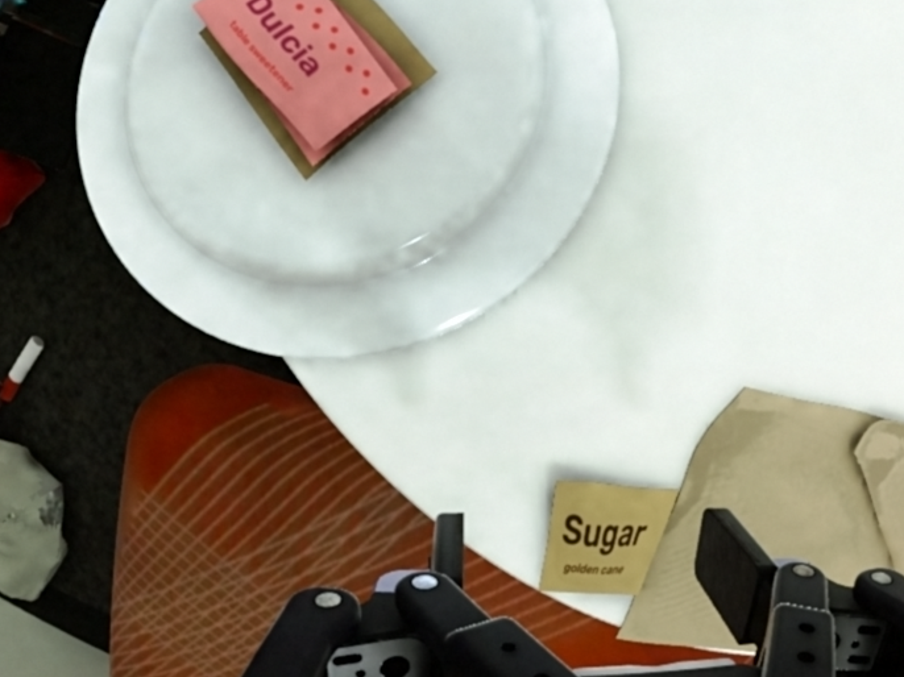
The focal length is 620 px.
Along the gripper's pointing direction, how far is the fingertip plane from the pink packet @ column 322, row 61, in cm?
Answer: approximately 1.2 cm
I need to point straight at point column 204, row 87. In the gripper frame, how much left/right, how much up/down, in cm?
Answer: left by 11.4 cm; up by 13.3 cm
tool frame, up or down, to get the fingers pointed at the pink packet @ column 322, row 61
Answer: up
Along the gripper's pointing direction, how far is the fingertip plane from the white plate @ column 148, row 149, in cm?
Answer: approximately 2.8 cm
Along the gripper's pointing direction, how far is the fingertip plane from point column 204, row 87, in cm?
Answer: approximately 2.8 cm
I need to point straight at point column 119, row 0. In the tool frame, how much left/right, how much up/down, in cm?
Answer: left by 15.5 cm; up by 17.6 cm
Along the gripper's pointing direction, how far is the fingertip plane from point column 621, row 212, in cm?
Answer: approximately 4.5 cm
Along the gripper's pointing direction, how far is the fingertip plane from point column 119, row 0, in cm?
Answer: approximately 3.7 cm
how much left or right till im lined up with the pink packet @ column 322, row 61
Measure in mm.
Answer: left by 72 mm
